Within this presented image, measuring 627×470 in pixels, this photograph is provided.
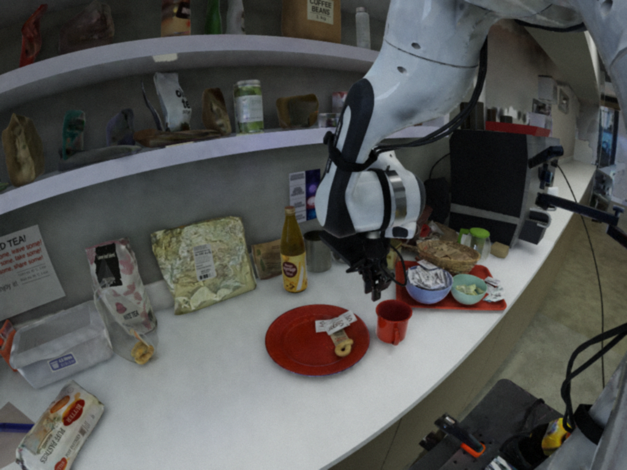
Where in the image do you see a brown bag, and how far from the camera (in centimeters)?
[17, 152], 34.6 centimeters

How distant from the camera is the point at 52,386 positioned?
468 mm

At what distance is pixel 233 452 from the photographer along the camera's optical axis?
16.34 inches

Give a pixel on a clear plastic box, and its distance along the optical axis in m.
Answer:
(81, 346), 0.529 m

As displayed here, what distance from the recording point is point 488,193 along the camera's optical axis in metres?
1.08

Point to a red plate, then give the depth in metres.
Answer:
(297, 342), 0.694 metres

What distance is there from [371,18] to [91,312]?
4.469 ft

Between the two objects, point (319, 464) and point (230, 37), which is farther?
point (230, 37)

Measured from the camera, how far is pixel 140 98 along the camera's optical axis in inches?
24.02

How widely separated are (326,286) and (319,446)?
544 mm

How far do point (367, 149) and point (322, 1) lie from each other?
600mm

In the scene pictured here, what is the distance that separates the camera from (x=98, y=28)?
1.339ft

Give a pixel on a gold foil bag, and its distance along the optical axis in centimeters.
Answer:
(198,262), 81.2 centimeters

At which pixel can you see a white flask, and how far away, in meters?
(365,35), 0.722 meters

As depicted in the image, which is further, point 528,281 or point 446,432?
point 528,281

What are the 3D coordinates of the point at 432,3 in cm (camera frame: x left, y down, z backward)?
(-10.5, -20.5, -18.4)

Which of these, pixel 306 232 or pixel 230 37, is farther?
pixel 306 232

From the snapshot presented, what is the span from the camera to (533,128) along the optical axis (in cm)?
84.4

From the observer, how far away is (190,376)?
1.910ft

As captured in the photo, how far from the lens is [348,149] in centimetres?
33.5

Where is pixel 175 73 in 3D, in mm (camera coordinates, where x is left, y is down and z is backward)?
(344, -402, -591)

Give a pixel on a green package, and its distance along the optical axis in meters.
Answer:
(73,136), 0.451 meters

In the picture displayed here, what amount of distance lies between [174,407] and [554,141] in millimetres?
1712
